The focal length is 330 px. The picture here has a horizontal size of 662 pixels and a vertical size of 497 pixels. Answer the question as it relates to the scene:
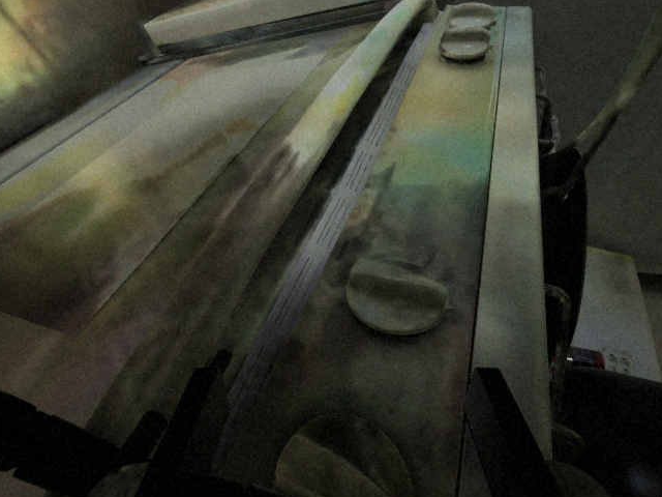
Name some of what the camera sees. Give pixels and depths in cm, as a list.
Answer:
- stove knob (423, 295): 16.6 cm
- stove knobs (462, 49): 36.1 cm

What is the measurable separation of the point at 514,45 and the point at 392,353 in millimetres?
422

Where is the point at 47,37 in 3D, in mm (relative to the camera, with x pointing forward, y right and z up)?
(703, -603, 450)

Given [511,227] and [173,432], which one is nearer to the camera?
[173,432]

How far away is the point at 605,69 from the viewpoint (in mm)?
524

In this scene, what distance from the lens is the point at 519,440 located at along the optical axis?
82 millimetres

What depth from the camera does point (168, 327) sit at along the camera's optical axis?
0.150 m

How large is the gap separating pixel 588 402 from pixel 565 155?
19.8 cm

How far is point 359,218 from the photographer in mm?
233

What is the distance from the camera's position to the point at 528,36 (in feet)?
1.317

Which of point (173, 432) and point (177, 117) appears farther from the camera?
point (177, 117)

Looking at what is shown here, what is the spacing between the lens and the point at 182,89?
0.588 m

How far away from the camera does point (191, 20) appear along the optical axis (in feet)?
2.394

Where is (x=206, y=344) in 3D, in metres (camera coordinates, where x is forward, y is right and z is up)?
(0.150, -0.054, -0.041)

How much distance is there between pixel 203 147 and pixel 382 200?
25.0 centimetres

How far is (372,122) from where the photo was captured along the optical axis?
0.320 meters

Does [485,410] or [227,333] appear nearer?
[485,410]

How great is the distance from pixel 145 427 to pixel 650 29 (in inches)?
13.59
